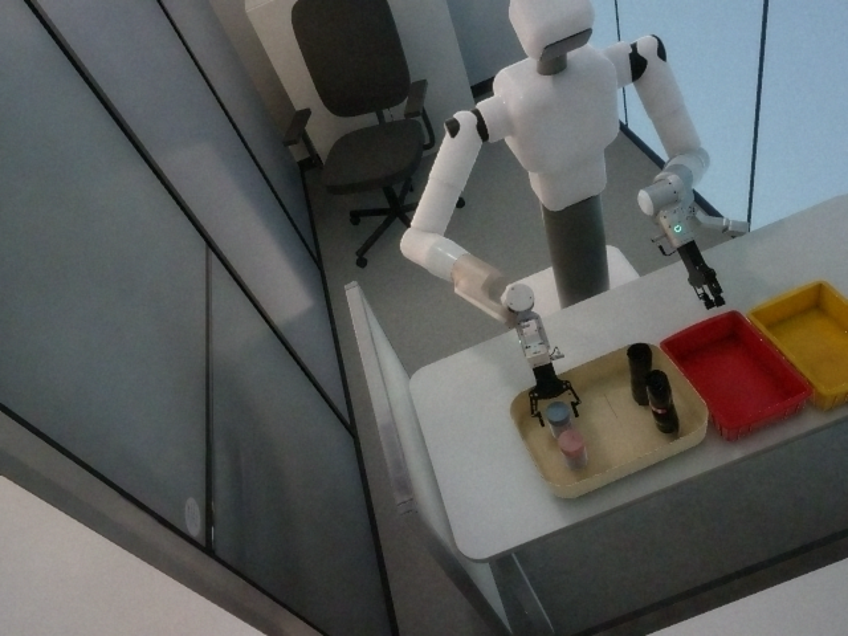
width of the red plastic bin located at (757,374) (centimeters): 18
